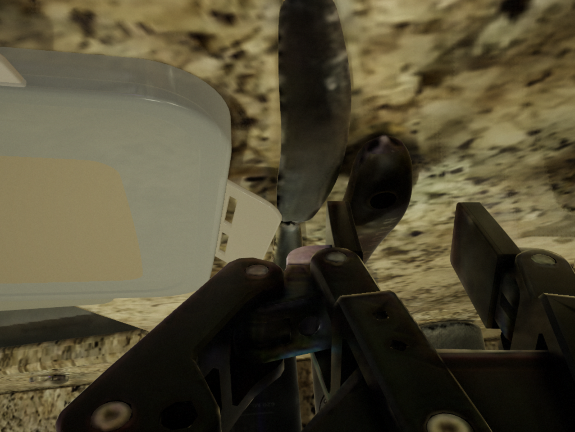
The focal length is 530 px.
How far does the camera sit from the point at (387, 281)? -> 320 mm
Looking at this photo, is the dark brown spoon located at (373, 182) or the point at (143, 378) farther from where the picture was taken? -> The dark brown spoon located at (373, 182)
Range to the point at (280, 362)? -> 123 mm
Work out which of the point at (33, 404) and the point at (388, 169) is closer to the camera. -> The point at (388, 169)
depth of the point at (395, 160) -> 157 mm
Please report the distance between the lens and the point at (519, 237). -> 261 mm
